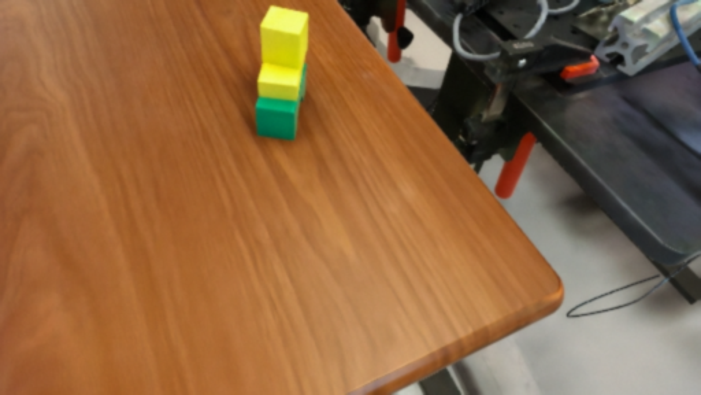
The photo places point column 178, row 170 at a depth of 32.2 centimetres.
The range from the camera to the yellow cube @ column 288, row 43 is 31.8 centimetres.
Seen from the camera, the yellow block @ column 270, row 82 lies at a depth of 32.3 centimetres.
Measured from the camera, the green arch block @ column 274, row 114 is 33.1 centimetres away.
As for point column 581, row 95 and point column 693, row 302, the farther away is point column 693, row 302.
